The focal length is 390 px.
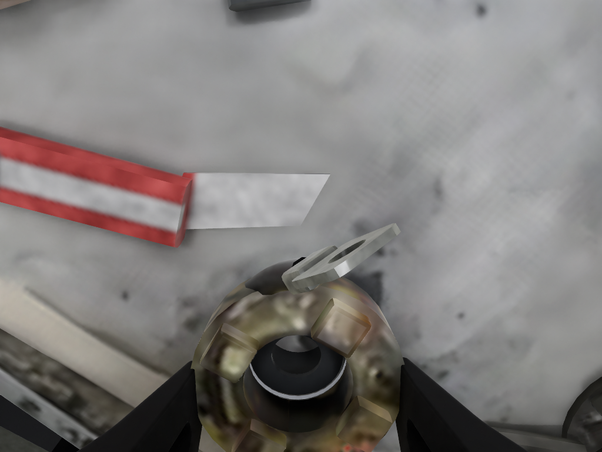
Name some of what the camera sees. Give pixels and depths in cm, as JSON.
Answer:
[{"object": "red utility knife", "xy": [114, 183], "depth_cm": 10.3}]

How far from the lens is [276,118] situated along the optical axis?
0.106m

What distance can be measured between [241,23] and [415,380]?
9.6cm

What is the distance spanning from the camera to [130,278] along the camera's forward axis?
12.2 cm

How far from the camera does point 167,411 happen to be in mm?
78

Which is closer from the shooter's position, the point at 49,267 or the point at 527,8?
the point at 527,8

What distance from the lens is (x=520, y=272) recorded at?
118 millimetres

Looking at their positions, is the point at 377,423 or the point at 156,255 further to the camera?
the point at 156,255

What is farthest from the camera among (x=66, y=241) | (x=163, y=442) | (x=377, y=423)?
(x=66, y=241)

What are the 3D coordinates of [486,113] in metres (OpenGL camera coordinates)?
(0.050, 0.030, -0.105)

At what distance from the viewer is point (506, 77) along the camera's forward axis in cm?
10.2

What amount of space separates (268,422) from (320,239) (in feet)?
0.168

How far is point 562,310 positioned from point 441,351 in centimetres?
3.9

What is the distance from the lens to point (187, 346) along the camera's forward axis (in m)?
0.129

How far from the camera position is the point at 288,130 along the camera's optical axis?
107 mm

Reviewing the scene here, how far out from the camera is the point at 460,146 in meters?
0.108

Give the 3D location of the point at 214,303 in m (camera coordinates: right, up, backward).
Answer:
(-0.027, -0.025, -0.124)

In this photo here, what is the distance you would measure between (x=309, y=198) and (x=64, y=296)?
8.4cm
